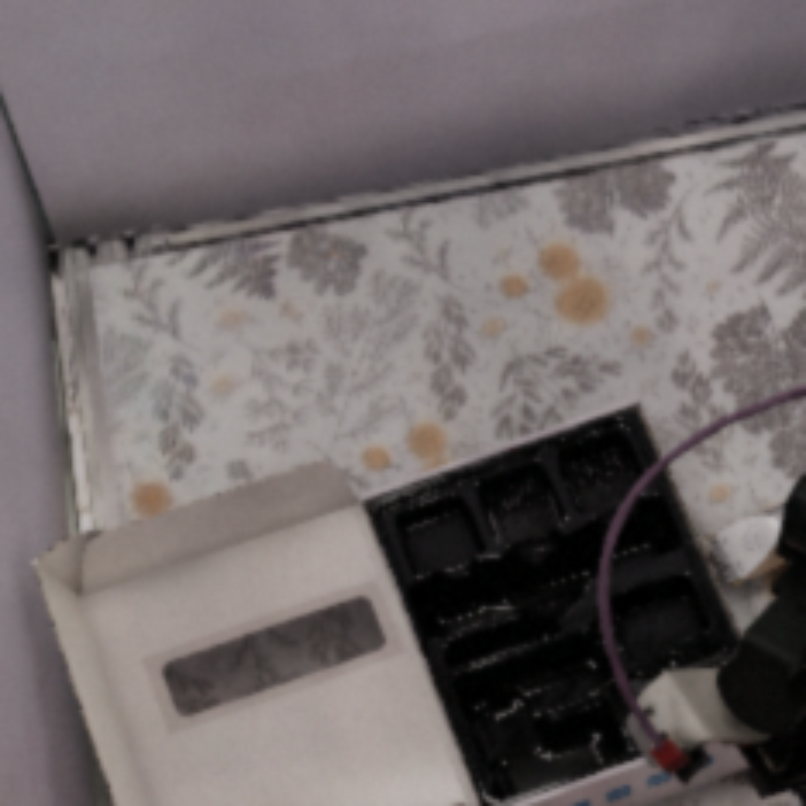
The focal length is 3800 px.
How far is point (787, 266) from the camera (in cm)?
277.8
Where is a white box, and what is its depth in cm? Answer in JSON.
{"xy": [229, 697], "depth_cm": 258.3}
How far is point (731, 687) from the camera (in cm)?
228.8
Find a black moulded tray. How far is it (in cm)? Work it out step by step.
Position in the image: (535, 632)
Opposite edges: (501, 455), (614, 768)
Apparent size = √((614 − 501)² + (768 − 455)²) = 333 px
Physical size ≈ 24.1 cm
Depth = focal length × physical size ÷ apparent size = 3800 × 24.1 ÷ 333 = 275.0 cm
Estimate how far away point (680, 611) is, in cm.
261.2
